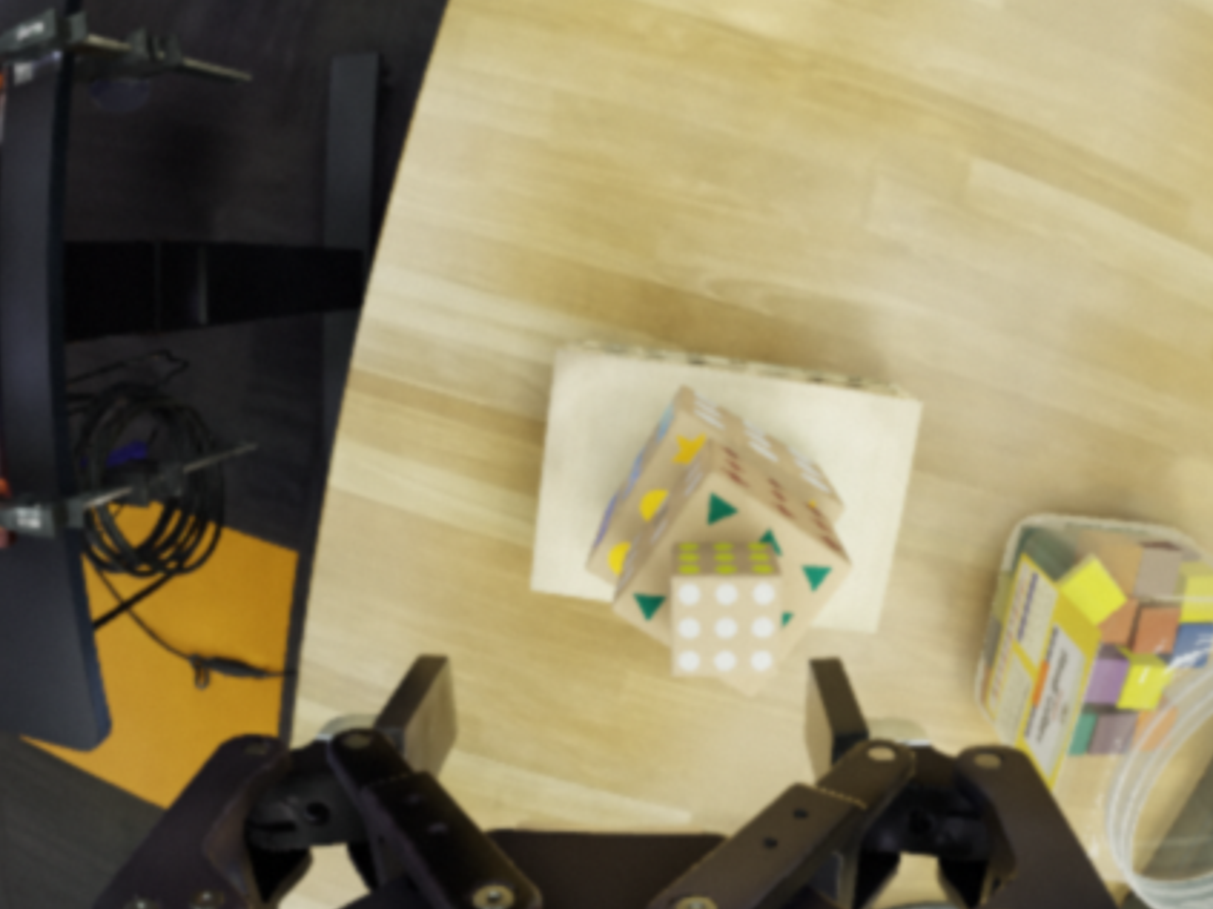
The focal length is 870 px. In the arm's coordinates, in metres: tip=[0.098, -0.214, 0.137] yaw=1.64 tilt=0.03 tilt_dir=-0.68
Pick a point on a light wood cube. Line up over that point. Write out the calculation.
Light wood cube: pixel (663, 460)
Spot straight below the gripper: (643, 594)
Error right in the image ≈ 0.004 m
Error up in the image ≈ 0.030 m
Image right, in the arm's axes = (cos(yaw), sin(yaw)) = (cos(1.64), sin(1.64)) = (-0.069, 0.998)
Image up, in the arm's axes = (-sin(yaw), cos(yaw)) = (-0.998, -0.069)
Move = error right * image right + error up * image up = 0.004 * (-0.069, 0.998) + 0.030 * (-0.998, -0.069) = (-0.030, 0.002) m
Target = tip + move = (0.098, -0.214) + (-0.030, 0.002) = (0.068, -0.212) m
Length of the move = sqrt((-0.030)^2 + 0.002^2) = 0.030 m
Lined up before the move (within 0.02 m)? 0.030 >= 0.02, so no
